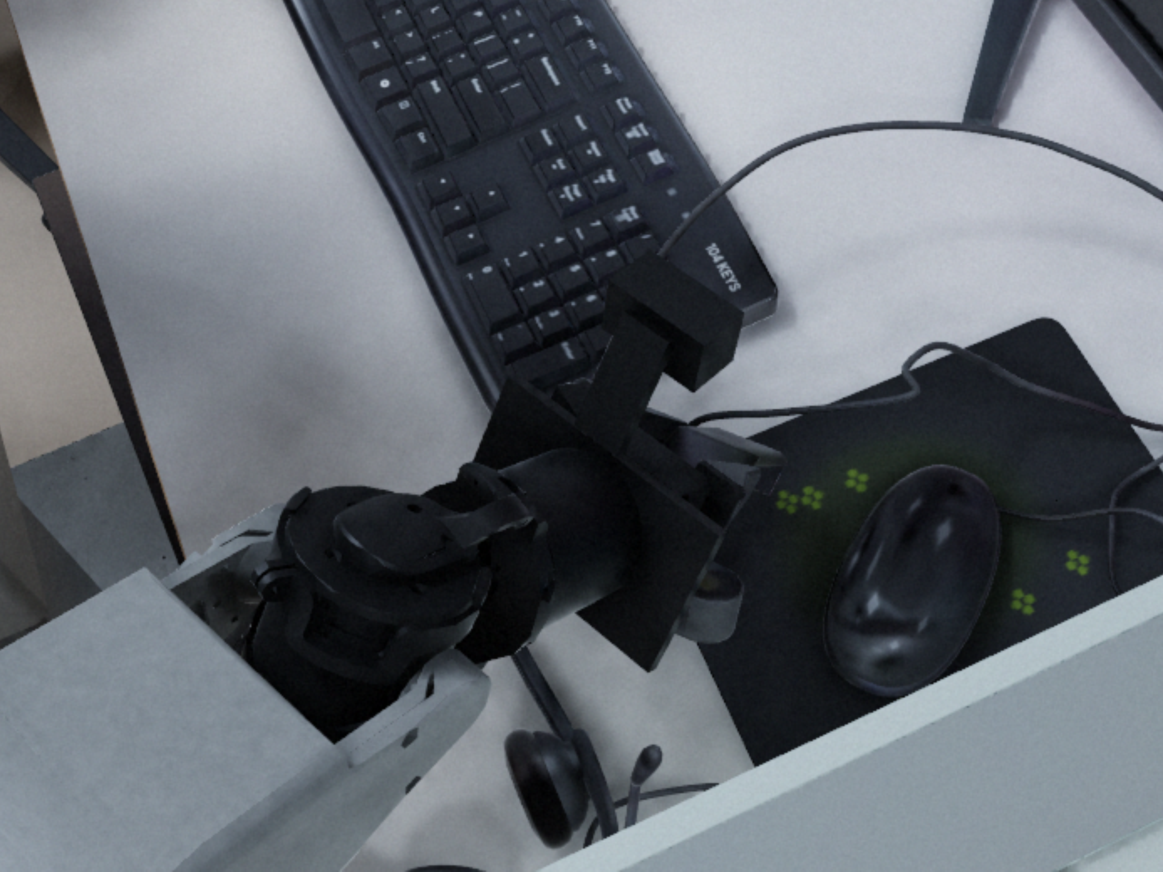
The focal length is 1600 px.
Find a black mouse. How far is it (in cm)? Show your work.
Location: (894, 560)
Opposite edges: (860, 689), (968, 472)
Size in pixels = √((968 − 860)² + (689 − 472)²) = 242 px
Real size ≈ 10.7 cm
Distance = focal length × real size ÷ size in pixels = 1600 × 10.7 ÷ 242 = 70.7 cm
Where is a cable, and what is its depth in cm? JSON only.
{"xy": [738, 413], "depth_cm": 68.0}
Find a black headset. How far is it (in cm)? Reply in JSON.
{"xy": [575, 778], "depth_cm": 63.7}
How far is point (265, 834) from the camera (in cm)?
41.9
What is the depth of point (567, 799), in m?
0.63
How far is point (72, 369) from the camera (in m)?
1.73
